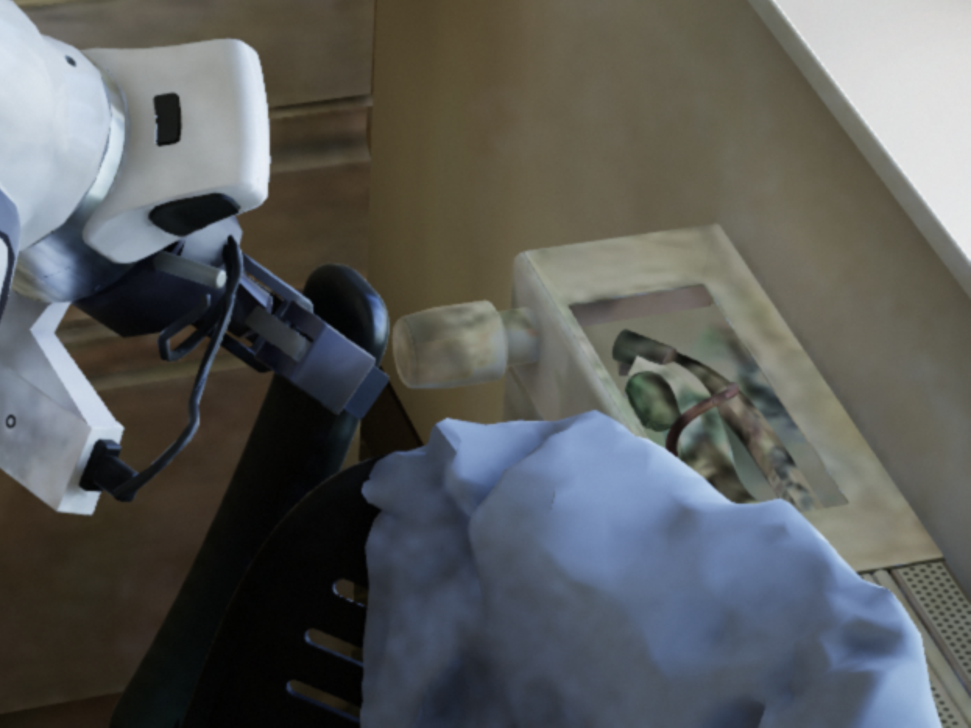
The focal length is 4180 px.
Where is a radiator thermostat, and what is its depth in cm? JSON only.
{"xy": [435, 356], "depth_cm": 222.0}
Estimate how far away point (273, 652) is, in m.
1.720
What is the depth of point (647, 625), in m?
1.556
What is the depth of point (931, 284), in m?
2.062
